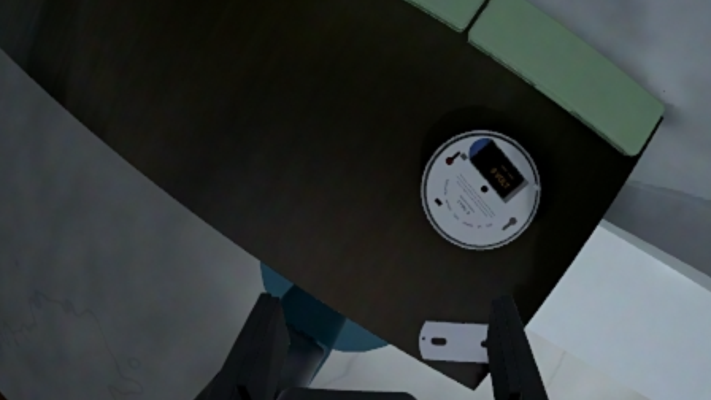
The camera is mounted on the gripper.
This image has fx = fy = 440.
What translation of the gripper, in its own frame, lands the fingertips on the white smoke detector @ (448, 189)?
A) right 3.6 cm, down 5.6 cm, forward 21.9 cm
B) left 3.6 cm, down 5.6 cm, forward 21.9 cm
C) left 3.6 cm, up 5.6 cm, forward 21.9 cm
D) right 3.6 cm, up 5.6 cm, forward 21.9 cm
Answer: A
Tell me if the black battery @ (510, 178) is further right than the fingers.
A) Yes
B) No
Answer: A
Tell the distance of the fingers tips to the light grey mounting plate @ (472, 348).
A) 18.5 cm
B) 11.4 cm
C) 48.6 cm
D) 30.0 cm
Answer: D
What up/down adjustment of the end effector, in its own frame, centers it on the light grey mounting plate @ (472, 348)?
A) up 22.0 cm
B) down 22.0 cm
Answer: B
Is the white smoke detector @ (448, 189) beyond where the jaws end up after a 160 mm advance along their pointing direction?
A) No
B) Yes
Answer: B
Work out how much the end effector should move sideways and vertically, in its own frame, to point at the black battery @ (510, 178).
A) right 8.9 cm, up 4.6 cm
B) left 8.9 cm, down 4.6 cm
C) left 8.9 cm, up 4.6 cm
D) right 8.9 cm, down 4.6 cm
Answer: D
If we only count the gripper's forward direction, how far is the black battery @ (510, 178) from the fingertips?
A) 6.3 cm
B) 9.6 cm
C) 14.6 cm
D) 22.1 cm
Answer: D
